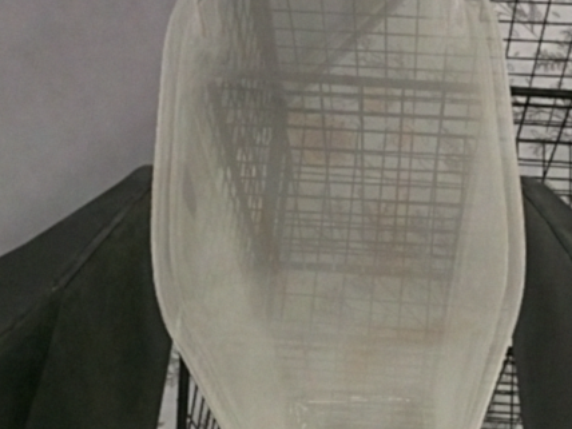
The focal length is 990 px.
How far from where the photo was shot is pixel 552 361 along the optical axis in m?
0.117

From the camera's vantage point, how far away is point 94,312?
0.107m

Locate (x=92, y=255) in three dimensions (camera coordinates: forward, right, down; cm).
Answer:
(10.5, -2.0, 0.4)

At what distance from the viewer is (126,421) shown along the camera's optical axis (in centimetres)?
12.3

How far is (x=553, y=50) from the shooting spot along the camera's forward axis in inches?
20.94

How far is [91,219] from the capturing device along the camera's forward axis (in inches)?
4.60

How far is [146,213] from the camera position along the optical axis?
0.418 ft

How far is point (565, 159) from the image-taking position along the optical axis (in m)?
0.501

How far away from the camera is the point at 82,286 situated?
0.102 meters

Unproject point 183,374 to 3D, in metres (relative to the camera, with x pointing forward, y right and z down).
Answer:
(0.317, -0.032, 0.051)

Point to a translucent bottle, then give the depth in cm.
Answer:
(396,123), 9.6 cm

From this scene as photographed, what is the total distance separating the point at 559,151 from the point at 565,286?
41.3 centimetres
